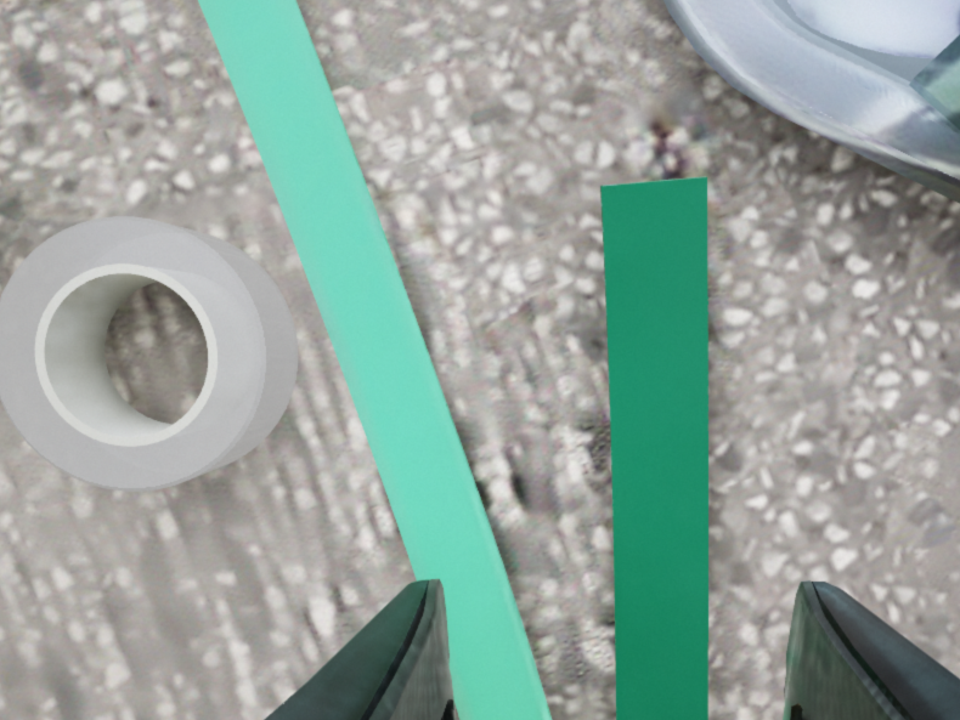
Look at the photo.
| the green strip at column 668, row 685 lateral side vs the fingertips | right |
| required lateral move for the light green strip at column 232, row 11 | left |
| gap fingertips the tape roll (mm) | 91 |
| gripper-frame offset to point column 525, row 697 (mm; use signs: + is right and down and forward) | (-12, 48, 38) |
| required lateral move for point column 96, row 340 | left |
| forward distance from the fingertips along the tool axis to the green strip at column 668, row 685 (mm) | 44 |
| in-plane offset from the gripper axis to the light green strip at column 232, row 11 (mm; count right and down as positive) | (-59, -51) |
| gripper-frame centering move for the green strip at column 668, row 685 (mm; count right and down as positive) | (13, 52) |
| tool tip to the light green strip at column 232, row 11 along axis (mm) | 90 |
